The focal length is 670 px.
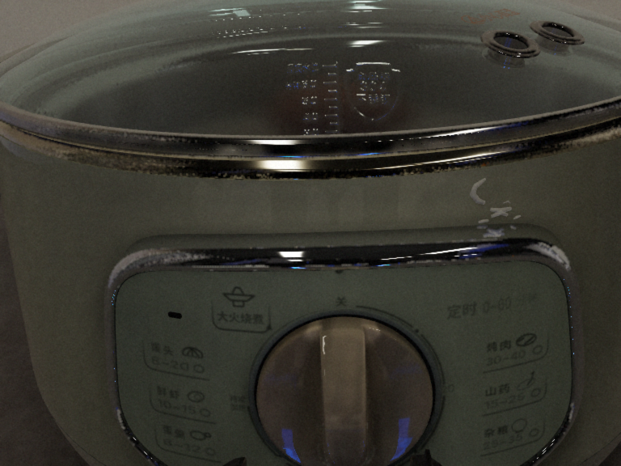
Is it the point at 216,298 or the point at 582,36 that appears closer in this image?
the point at 216,298

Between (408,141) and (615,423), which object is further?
(615,423)

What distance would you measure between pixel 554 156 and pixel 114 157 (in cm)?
9.9

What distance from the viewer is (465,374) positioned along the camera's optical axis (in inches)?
5.92

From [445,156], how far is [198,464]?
9.4 centimetres

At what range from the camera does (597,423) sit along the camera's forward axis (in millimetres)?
189

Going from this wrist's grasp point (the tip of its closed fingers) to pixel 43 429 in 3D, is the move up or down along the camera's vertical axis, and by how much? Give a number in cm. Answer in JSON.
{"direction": "down", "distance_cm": 3.1}

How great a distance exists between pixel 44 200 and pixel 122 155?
3.5cm

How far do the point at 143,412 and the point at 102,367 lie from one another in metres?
0.024

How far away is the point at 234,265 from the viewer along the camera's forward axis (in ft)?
0.465

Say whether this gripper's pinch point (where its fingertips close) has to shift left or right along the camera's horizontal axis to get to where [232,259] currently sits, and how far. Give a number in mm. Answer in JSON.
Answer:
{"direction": "left", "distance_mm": 20}

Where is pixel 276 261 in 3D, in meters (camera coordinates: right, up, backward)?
(-0.007, -0.006, -0.140)

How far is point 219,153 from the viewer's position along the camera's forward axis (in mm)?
142

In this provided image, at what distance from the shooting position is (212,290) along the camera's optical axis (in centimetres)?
14.6

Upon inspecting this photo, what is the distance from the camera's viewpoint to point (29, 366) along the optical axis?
1.013 ft

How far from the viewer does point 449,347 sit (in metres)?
0.147

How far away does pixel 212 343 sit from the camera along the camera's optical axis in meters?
0.150

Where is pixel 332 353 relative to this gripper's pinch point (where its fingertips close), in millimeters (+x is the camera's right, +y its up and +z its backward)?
(1, 23, -10)

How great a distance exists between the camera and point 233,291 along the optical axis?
0.145 meters

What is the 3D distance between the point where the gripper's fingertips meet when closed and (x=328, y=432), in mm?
12

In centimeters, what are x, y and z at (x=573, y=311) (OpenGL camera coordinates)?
(6.1, -1.8, -15.4)

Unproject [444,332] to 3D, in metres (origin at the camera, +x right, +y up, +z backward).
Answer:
(0.029, -0.022, -0.146)

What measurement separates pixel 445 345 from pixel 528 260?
2.6 centimetres

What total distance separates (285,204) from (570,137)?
0.066 metres
